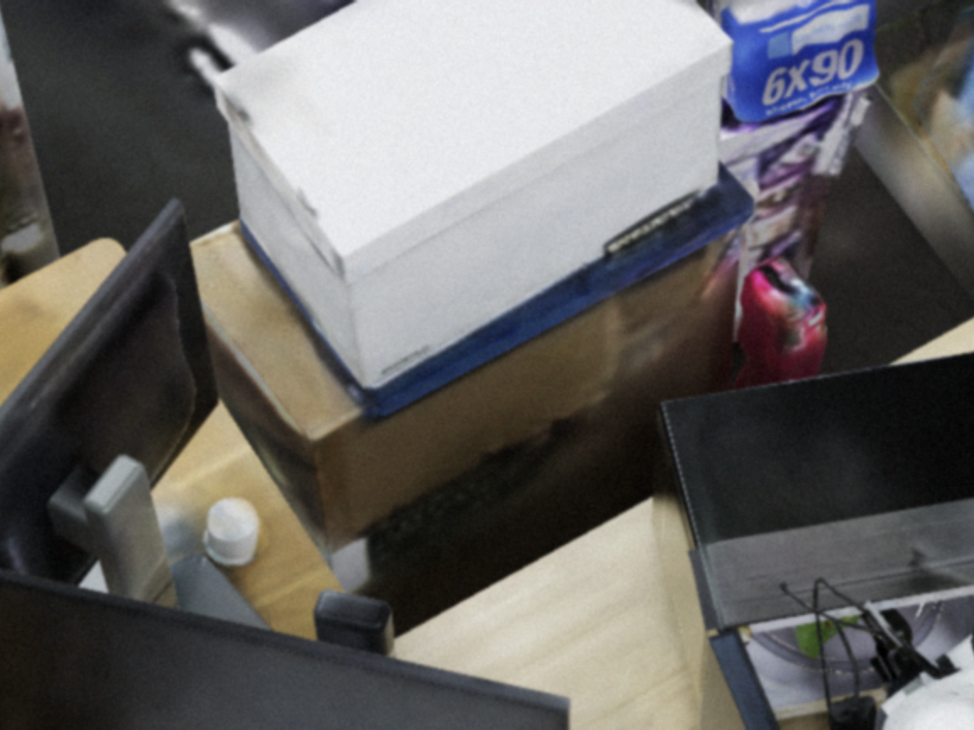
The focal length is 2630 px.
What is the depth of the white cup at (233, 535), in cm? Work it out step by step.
Real size ≈ 7.4 cm
Edges: (217, 502), (248, 564)
Size in pixels = √((248 - 217)² + (564 - 502)²) = 69 px
Depth = focal length · real size / size in pixels = 2630 · 7.4 / 69 = 282.1 cm
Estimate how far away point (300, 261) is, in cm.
289.4
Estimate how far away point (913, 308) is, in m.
3.890
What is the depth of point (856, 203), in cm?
400.2
